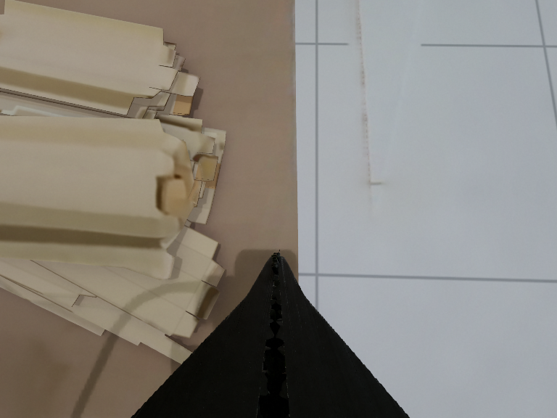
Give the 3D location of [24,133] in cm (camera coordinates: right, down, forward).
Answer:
(-17.8, -5.3, 15.2)

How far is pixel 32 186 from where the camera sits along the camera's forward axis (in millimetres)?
148

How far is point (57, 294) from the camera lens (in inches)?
5.74

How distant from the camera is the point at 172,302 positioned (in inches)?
5.56

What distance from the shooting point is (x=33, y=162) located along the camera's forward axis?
152 millimetres

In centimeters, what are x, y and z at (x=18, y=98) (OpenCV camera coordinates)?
(-19.5, -8.3, 16.3)

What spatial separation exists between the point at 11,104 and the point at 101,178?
97 mm

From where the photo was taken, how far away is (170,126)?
0.163m

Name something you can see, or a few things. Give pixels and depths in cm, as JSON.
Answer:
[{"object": "cardboard blank", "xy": [41, 38], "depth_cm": 17.1}, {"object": "flat blank", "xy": [50, 305], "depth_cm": 15.4}]

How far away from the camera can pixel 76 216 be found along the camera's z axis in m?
0.141

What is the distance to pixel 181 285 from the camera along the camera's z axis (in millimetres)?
143

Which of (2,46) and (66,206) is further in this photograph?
(2,46)

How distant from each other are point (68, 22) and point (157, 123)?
0.118 m

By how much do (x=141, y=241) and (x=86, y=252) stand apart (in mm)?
34

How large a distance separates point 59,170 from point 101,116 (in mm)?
47

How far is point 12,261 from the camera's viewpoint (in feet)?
0.490

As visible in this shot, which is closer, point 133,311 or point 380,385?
point 380,385
